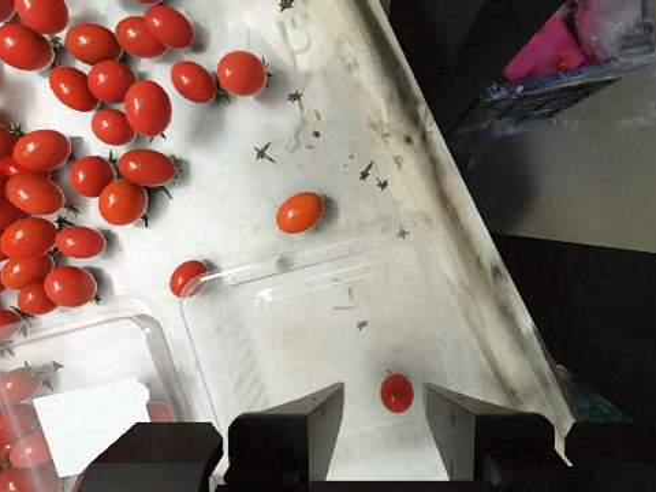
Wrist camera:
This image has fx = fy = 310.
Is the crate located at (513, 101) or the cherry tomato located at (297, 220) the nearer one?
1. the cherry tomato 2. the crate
1
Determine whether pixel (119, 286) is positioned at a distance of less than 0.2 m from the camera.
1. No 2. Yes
1
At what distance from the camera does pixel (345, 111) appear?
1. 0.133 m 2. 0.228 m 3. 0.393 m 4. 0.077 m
2
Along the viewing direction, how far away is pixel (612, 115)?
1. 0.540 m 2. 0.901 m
2
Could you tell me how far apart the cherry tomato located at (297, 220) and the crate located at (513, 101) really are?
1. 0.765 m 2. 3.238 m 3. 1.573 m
1
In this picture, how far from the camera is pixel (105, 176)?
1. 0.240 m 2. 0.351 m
1
